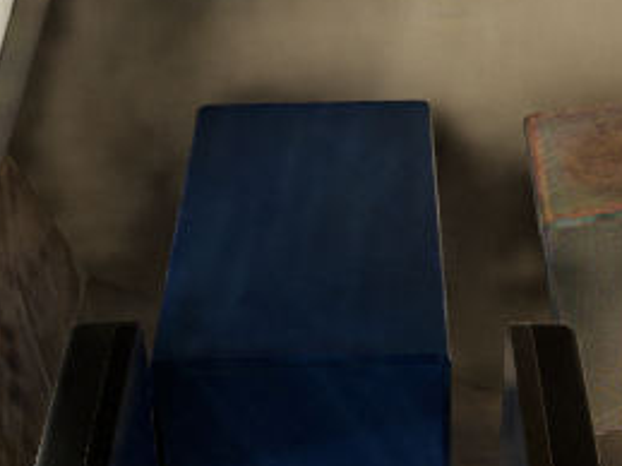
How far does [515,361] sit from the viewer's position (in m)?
0.16

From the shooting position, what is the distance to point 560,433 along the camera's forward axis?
15.1 cm

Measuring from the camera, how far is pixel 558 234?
0.20 meters

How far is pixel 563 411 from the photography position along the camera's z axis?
0.504ft

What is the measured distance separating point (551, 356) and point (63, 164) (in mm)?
85

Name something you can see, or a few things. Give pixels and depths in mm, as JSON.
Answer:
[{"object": "blue block", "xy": [265, 284], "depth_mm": 183}]

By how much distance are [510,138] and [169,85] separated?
0.04 m

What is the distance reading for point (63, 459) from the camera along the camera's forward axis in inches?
5.85

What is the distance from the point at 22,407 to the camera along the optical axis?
0.20 metres

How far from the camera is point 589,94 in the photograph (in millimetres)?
219

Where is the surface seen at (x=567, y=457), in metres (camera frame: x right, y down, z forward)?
(0.021, 0.018, 0.148)

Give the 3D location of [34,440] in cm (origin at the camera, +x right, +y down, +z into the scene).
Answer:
(-3.0, 2.3, 20.0)

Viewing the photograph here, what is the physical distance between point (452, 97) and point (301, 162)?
0.03 metres

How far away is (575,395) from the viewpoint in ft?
0.51
